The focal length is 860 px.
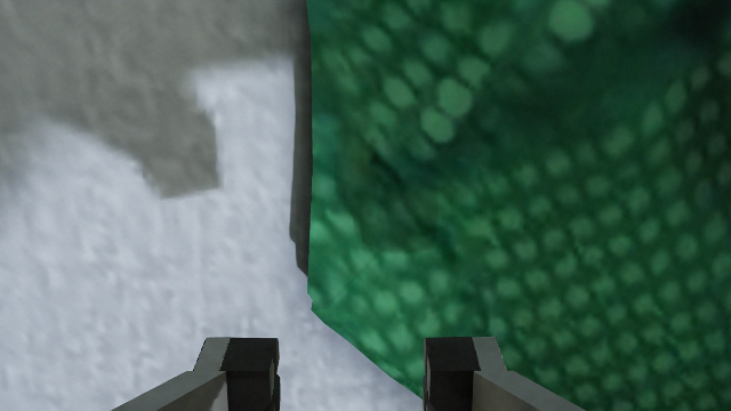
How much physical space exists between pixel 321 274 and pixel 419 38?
0.062 meters

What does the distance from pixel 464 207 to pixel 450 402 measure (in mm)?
51

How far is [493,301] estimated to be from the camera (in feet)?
0.695

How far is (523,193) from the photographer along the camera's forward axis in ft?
0.650

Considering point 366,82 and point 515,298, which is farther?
point 515,298

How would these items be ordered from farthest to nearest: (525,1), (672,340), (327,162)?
(672,340)
(327,162)
(525,1)

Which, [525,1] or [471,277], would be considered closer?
[525,1]

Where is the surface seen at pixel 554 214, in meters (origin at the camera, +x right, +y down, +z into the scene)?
(0.044, 0.002, 0.201)

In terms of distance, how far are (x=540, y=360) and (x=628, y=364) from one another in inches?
0.96

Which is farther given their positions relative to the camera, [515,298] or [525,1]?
[515,298]

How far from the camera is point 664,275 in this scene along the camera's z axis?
0.702ft

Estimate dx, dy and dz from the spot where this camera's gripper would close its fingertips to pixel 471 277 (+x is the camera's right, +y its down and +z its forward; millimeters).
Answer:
(28, -16, 26)

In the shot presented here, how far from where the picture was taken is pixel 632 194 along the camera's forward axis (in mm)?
202

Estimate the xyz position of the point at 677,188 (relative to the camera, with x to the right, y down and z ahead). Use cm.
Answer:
(7.4, -0.4, 20.5)

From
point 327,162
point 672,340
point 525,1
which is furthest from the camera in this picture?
point 672,340

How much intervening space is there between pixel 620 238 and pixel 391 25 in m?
0.077

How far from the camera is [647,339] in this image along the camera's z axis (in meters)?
0.222

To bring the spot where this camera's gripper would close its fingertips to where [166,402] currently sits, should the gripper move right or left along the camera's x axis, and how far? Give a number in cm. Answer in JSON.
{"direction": "left", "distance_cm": 3.1}

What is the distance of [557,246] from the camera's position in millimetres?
206

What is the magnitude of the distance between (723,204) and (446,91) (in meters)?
0.080

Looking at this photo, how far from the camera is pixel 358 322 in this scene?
0.211 m

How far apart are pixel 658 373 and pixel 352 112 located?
10.9 cm

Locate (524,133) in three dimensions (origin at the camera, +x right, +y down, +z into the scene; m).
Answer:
(0.035, -0.016, 0.190)

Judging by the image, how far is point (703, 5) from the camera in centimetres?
18.6

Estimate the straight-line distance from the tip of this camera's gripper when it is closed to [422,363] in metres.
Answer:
0.038

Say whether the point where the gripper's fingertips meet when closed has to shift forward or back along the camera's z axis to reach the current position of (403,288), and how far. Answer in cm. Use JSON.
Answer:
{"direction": "forward", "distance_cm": 2.5}

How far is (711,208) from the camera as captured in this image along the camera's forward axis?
21.0 cm
